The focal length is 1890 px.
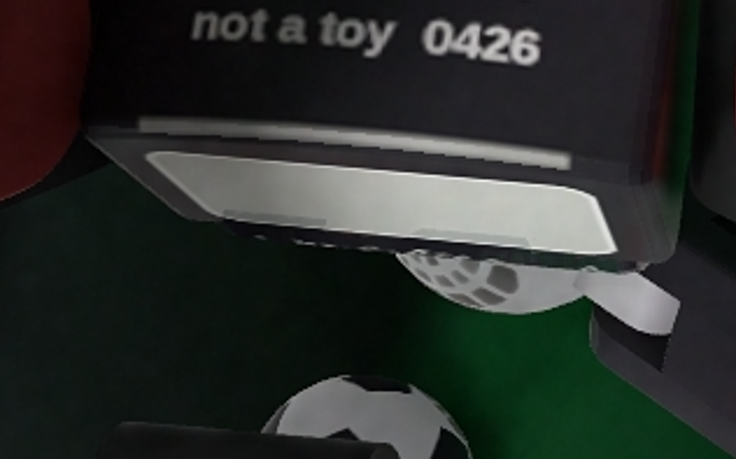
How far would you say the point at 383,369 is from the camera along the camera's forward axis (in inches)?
22.36

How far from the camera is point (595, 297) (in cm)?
41.1

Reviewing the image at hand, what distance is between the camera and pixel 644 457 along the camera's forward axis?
0.482 metres

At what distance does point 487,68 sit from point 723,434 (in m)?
0.272

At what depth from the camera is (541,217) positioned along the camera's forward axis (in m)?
0.147

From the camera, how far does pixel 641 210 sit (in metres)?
0.141

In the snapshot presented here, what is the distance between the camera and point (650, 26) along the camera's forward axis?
0.446 ft

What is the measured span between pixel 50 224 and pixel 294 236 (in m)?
0.561

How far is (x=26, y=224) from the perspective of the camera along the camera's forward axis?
2.405 ft

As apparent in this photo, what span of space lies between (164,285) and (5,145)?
1.714 ft

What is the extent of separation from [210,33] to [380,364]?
430 millimetres

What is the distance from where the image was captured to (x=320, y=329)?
0.589 meters

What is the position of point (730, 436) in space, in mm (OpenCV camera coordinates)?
(76, 43, 393)

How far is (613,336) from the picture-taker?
0.406m

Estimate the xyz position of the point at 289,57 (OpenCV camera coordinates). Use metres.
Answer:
(-0.006, -0.012, 0.139)

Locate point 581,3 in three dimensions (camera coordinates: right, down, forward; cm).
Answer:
(1.5, -1.6, 13.6)
